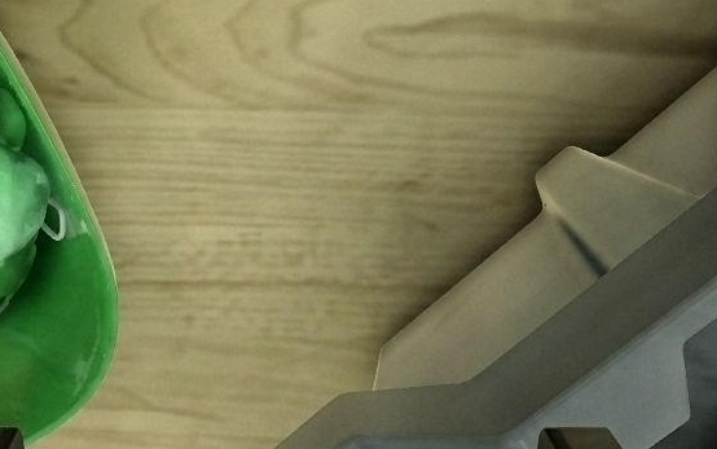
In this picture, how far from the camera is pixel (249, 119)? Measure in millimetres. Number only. 319
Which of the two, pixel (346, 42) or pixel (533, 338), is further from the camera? pixel (346, 42)
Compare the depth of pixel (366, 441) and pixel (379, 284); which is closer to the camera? pixel (366, 441)
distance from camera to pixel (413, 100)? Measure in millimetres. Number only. 318
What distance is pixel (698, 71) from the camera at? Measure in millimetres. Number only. 316
